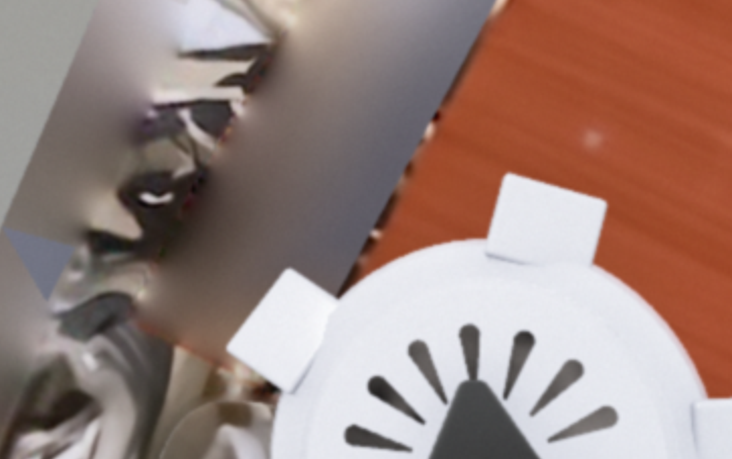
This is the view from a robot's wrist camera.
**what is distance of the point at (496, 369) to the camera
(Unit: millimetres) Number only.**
128

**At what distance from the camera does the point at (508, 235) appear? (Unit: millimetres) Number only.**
137

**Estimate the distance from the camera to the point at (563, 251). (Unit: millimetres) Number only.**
137

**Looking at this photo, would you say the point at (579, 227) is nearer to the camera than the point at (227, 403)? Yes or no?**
Yes

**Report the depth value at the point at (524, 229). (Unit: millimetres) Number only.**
138

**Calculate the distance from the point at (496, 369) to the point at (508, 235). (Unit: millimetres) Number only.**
27

